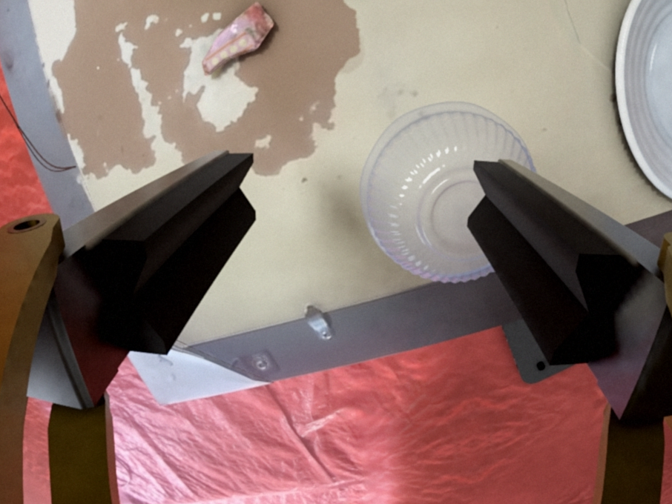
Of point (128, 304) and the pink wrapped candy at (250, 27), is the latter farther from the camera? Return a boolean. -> true
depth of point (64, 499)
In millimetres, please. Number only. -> 40
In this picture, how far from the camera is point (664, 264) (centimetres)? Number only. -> 4.5
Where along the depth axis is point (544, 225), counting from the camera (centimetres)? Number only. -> 6.9
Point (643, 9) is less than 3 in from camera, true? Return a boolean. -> false
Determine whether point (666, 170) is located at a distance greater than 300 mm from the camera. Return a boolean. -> false
